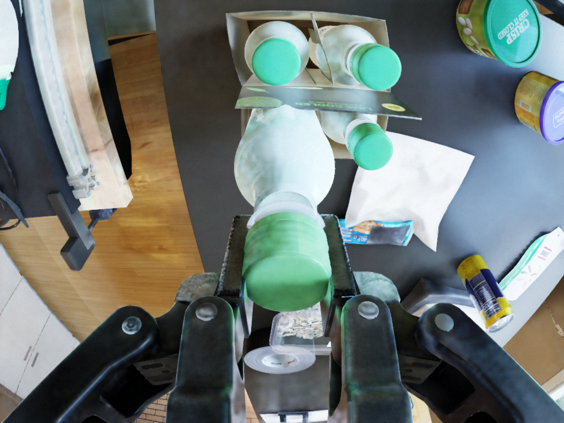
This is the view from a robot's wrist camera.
> Which direction and how far sideways to align the fingertips with the white rectangular sheet at [386, 194]?
[A] left: 14 cm
[B] right: 14 cm
B
> If the gripper moves 10 cm in the direction it points, is it still short of the white rectangular sheet at [386, 194], or not?
[A] No
[B] Yes
B
